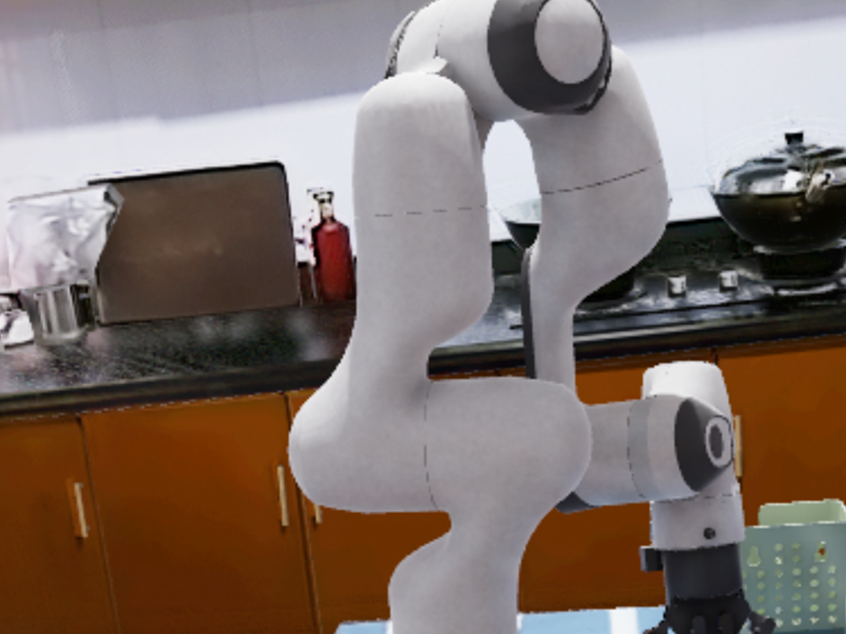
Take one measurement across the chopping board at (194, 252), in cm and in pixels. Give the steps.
True size ≈ 31.9 cm
Edge pixels: (185, 167), (201, 317)
Size in the image = √((201 − 185)² + (317 − 167)²) = 151 px
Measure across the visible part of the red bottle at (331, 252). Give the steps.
True size ≈ 23.4 cm
Edge pixels: (322, 189), (338, 302)
Size in the image = √((338 − 322)² + (302 − 189)²) = 114 px
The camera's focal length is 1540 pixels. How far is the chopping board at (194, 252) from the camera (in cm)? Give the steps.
Depth = focal length × true size ÷ size in the image = 1540 × 31.9 ÷ 151 = 325.3 cm
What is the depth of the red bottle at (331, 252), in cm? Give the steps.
Depth = focal length × true size ÷ size in the image = 1540 × 23.4 ÷ 114 = 316.1 cm
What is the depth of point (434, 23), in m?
1.253
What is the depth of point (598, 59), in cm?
120.6
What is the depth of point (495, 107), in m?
1.237
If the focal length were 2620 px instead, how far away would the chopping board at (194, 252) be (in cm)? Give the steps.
Depth = focal length × true size ÷ size in the image = 2620 × 31.9 ÷ 151 = 553.5 cm
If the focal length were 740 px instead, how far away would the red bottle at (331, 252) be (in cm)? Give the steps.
Depth = focal length × true size ÷ size in the image = 740 × 23.4 ÷ 114 = 151.9 cm
